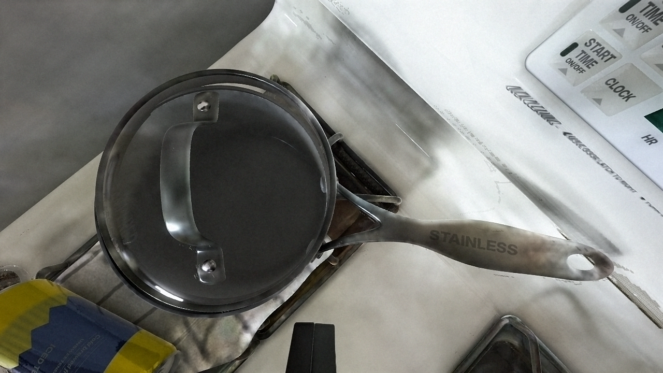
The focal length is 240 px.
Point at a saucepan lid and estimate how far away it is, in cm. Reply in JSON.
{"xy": [217, 183], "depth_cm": 15.5}
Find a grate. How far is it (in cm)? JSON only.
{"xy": [526, 332], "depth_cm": 25.0}
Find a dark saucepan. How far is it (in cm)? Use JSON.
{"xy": [548, 259], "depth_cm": 13.8}
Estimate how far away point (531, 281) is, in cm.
27.9
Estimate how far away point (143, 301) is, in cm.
23.5
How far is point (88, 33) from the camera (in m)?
0.224
